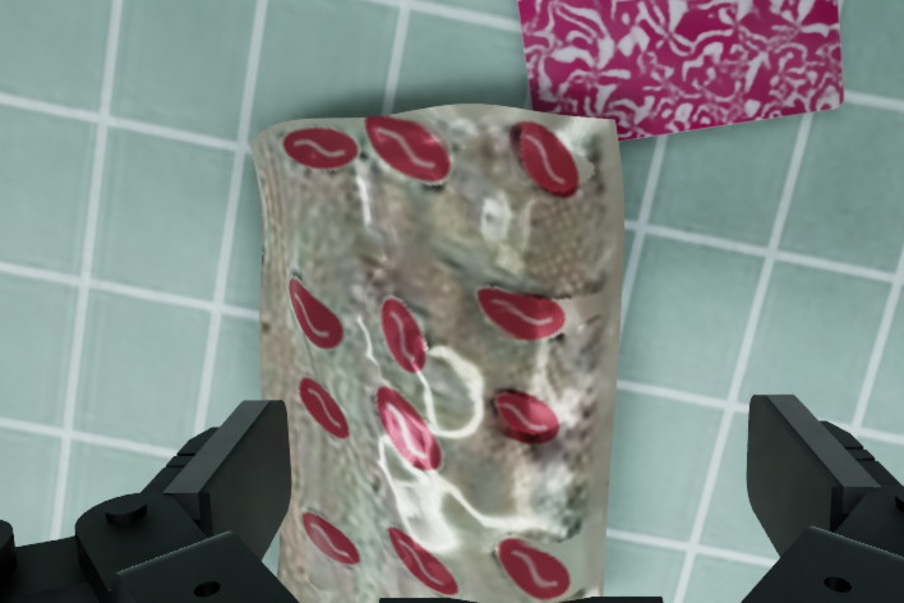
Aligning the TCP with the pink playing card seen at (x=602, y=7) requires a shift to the right.
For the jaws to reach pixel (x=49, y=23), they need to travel 128 mm left, 83 mm up and 77 mm forward.
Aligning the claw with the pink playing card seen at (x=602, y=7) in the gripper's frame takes 23 mm right and 88 mm up.
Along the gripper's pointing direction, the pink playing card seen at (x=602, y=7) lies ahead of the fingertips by 79 mm.
